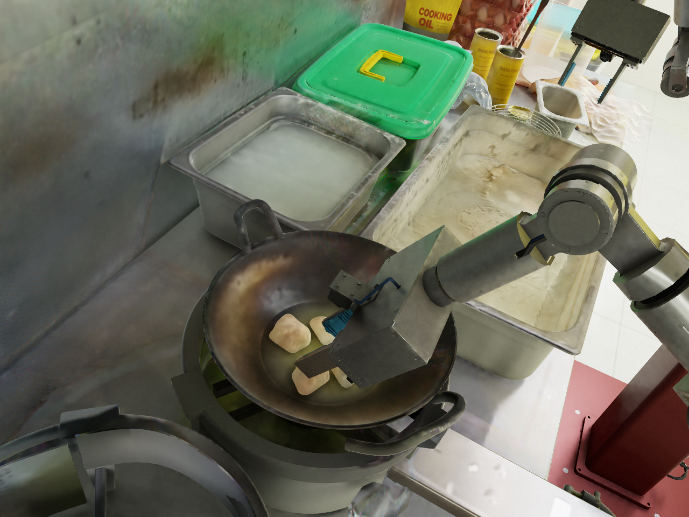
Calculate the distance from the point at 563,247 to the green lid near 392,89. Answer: 78.7 cm
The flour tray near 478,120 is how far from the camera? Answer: 113.6 cm
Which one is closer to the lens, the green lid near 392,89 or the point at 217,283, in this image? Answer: the point at 217,283
